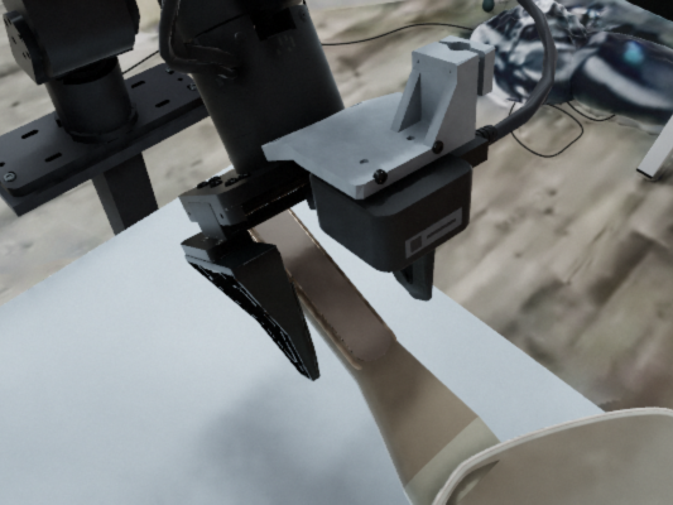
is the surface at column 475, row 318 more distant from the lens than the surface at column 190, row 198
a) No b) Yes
b) Yes
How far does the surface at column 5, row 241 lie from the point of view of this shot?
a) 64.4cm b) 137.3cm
b) 137.3cm
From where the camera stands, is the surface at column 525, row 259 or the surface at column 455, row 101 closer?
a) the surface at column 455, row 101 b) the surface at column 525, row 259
a) the surface at column 455, row 101
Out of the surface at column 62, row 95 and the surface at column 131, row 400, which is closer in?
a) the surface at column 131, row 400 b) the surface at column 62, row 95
a) the surface at column 131, row 400
